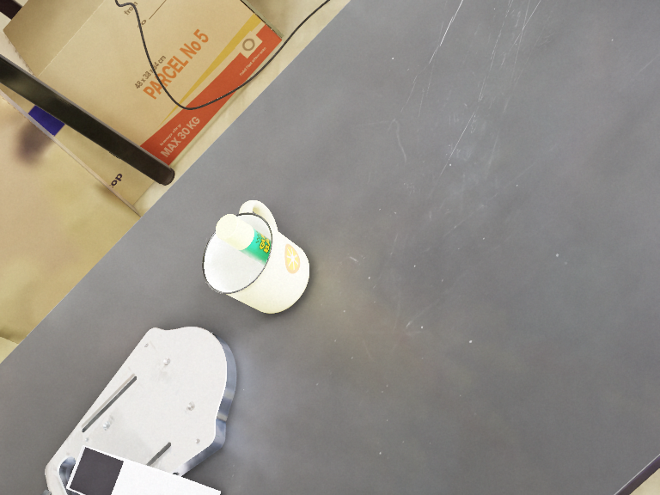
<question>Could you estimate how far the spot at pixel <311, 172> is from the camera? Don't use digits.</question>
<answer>one thousand two hundred thirty millimetres</answer>
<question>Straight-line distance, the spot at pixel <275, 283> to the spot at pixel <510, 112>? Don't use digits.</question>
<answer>three hundred fourteen millimetres</answer>
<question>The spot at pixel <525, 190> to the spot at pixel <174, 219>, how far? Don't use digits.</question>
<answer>four hundred eighty-six millimetres</answer>
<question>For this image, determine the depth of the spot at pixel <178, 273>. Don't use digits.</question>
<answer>one thousand two hundred eighty-seven millimetres</answer>
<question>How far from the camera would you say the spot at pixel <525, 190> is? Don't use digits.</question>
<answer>one thousand fifty-nine millimetres</answer>
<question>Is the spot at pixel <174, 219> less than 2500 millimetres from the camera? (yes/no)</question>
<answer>yes</answer>
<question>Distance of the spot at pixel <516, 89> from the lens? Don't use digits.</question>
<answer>one thousand one hundred fourteen millimetres</answer>
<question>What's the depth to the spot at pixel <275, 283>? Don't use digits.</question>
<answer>one thousand one hundred twenty millimetres</answer>
